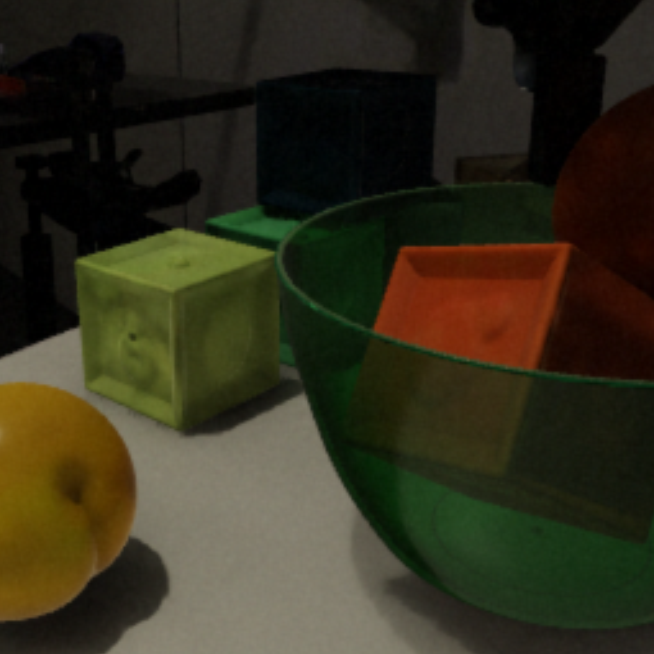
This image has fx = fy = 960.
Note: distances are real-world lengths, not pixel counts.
<question>How far is the spot at (185, 527) to the spot at (170, 170)? Roughly is fine.</question>
<answer>Between the spot at (185, 527) and the spot at (170, 170), the distance is 68 inches.</answer>
<question>what's the gap in depth from the spot at (645, 14) to the spot at (170, 170)
Roughly is fine.</question>
<answer>The spot at (170, 170) sits deeper in the scene than the spot at (645, 14), by 35 inches.</answer>
<question>how far behind the light green cube located at (175, 347), depth-wise, is the spot at (229, 188)? Roughly is fine.</question>
<answer>The distance from the camera to the spot at (229, 188) minus the distance to the light green cube located at (175, 347) comes out to 57 inches.</answer>
<question>depth of the spot at (221, 291) relative to the spot at (185, 527), how much more
Roughly is fine.</question>
<answer>Depth-wise, the spot at (221, 291) exceeds the spot at (185, 527) by 2 inches.</answer>
<question>Which of the spot at (339, 627) and the spot at (201, 260) is at the greater distance from the camera?</question>
<answer>Depth comparison of the spot at (339, 627) and the spot at (201, 260): the farther is the spot at (201, 260).</answer>
<question>dist the light green cube located at (175, 347) to the spot at (221, 291)? Roughly is fine.</question>
<answer>The 3D distance between the light green cube located at (175, 347) and the spot at (221, 291) comes to 1 inch.</answer>
